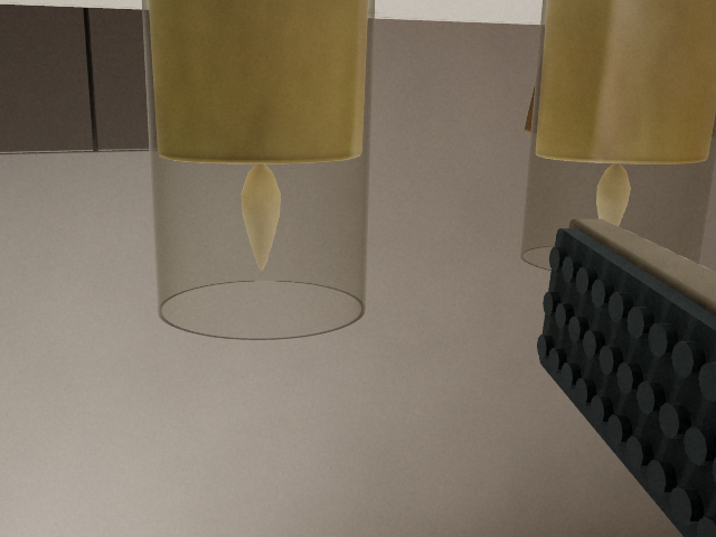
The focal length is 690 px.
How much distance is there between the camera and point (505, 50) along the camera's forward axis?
174.1 centimetres

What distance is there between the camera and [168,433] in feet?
5.104

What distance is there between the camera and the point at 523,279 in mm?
1927

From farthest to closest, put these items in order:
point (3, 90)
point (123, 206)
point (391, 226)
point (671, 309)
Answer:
point (391, 226), point (123, 206), point (3, 90), point (671, 309)

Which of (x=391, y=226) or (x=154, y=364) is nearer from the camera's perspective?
(x=154, y=364)

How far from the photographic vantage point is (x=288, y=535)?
176.8 cm

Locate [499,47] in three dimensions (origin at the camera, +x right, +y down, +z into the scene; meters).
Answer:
(0.335, -0.532, 1.732)

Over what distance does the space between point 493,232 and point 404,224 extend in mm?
270

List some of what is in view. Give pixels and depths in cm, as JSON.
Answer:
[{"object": "cream led candle", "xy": [225, 139], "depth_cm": 13.7}]

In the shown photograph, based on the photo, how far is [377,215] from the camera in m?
1.680

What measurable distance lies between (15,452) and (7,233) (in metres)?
0.477

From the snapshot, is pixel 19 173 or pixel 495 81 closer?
pixel 19 173

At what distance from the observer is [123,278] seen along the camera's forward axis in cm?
143.3

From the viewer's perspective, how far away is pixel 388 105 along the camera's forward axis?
1.630 meters

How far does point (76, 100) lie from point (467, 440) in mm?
1446

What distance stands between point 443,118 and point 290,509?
1051 millimetres

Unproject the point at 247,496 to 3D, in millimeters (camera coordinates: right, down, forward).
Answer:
(-275, 567, 1688)

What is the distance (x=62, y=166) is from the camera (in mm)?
1330
